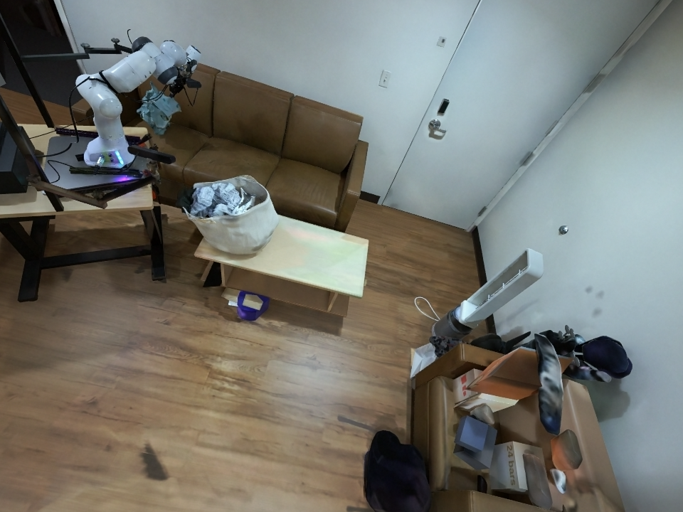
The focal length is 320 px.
(1) Distance of the white laundry bag at (255, 222) from the lens in m?
Solution: 1.76 m
(2) Find the distance between the teal shirt at (156, 116) and the camera. (Unit: m)
Solution: 2.16 m
(3) Taking depth into account, what's the distance between the coffee table at (328, 273) and the purple container at (254, 309) in m?
Solution: 0.55 m
(4) How far is the teal shirt at (156, 116) located from the white laundry bag at (255, 222) in m?
Solution: 1.17 m
(5) Less than 4 m from the camera: is that where the spot at pixel (89, 189) is?
Solution: yes
